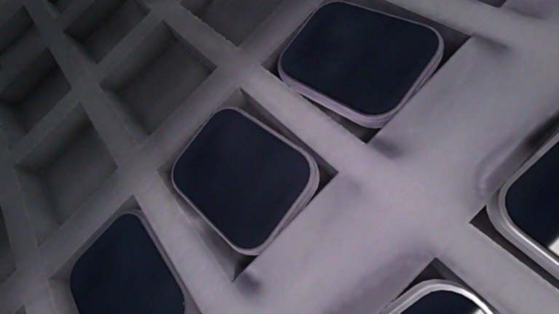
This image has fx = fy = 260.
Operator: What's the range from the camera to the surface at (x=169, y=24) (inches)?
Robot: 4.9 inches from the camera.
Operator: What's the straight distance from the surface at (x=488, y=39) over to the surface at (x=187, y=81) (inches)?
Robot: Roughly 4.4 inches.
Operator: Is the dark-topped rounded block near (x=390, y=67) less than 5 inches away from where the picture was taken?
Robot: Yes
